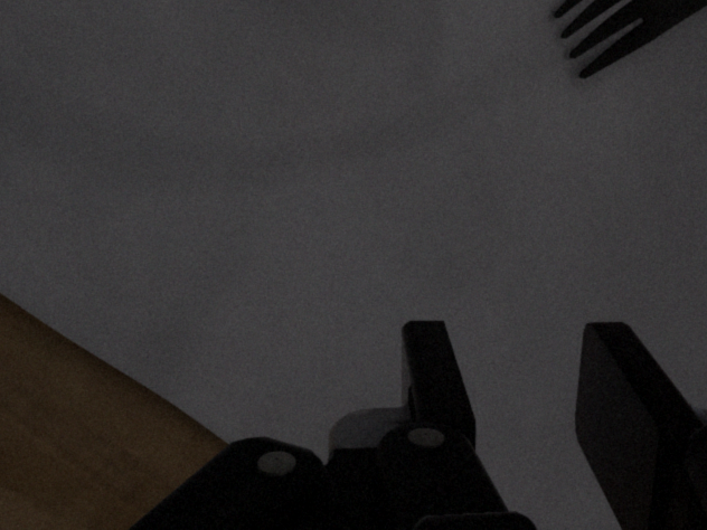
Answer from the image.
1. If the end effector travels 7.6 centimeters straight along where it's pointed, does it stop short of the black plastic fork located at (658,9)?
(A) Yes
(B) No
A
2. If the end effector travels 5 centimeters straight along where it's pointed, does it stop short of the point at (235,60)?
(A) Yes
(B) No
A
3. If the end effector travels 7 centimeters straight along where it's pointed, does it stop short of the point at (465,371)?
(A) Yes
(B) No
A
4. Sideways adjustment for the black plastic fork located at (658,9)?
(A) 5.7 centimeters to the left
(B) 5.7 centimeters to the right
B
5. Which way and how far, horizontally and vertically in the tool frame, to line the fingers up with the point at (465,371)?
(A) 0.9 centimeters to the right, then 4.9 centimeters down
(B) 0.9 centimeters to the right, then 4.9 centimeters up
A
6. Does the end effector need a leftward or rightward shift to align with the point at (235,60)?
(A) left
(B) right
A
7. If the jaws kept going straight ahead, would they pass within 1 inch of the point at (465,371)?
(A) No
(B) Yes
A
